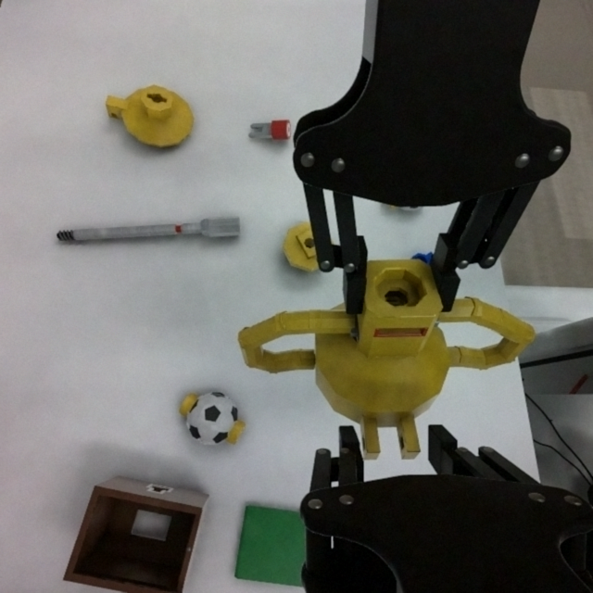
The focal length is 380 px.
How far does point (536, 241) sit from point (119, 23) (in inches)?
53.72

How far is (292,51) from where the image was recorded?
47.9 centimetres

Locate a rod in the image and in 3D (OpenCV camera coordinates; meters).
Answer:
[217, 229], at (-0.078, -0.066, 0.378)

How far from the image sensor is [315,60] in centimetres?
47.8

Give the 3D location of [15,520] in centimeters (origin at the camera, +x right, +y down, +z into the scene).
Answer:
(-22.2, 17.7, 30.2)

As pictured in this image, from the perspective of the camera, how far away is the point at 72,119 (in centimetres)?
41.5

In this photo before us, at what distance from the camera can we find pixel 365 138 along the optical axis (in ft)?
0.396

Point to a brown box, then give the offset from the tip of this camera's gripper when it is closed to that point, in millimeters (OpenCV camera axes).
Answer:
(119, 568), offset (-175, 123, 87)

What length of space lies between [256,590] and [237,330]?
8.38 inches

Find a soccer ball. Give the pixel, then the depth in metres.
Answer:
(208,426), 0.314 metres

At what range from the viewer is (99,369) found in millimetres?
343

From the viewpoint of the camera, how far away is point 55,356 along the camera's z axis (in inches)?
13.45

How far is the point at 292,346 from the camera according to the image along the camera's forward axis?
0.367 m

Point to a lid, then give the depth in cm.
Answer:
[149,115], 39.4 cm

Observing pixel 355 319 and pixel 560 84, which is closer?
pixel 355 319

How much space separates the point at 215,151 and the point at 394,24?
352 mm

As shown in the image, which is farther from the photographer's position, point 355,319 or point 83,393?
point 83,393

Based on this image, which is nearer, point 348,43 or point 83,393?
point 83,393

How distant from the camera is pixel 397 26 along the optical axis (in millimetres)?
103

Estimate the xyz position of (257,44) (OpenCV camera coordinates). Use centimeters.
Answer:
(-4.9, -31.4, 47.6)

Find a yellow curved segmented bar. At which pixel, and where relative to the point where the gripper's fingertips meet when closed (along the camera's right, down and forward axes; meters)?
(494, 355), offset (0.064, -0.040, 0.026)

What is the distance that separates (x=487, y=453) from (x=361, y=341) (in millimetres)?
69
